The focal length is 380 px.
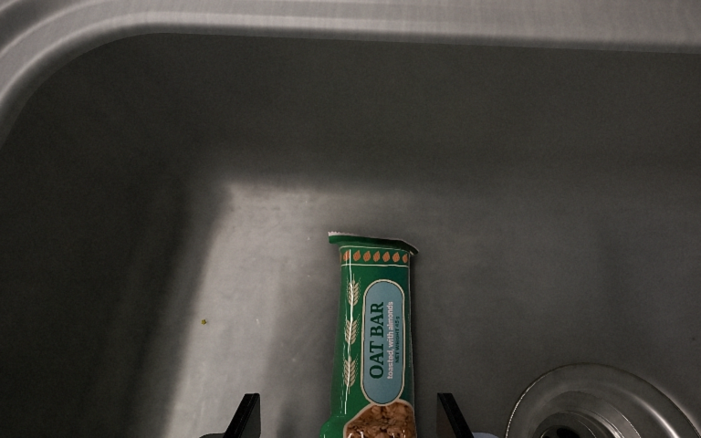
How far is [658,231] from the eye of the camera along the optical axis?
9.72 inches

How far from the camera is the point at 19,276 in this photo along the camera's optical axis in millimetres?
159

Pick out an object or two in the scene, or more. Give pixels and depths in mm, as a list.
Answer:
- green snack packet [381,371]: 201 mm

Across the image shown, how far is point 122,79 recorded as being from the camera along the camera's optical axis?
18.7 centimetres

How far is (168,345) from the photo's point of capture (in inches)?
8.84

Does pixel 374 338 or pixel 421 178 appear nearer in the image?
pixel 374 338

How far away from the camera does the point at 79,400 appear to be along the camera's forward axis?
18.9cm

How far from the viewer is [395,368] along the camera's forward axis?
20.2cm

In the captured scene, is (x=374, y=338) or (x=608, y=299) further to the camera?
(x=608, y=299)

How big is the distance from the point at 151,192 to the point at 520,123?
0.220 metres

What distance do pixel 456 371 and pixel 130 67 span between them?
0.781ft

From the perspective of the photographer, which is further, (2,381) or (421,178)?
(421,178)

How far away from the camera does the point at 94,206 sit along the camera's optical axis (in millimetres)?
196

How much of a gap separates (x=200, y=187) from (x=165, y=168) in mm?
25

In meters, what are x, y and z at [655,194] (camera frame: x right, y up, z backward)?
(0.194, 0.015, -0.242)

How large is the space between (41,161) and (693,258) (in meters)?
0.365

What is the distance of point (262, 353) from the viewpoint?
227 mm

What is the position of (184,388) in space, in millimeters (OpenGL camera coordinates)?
(-95, -97, -219)
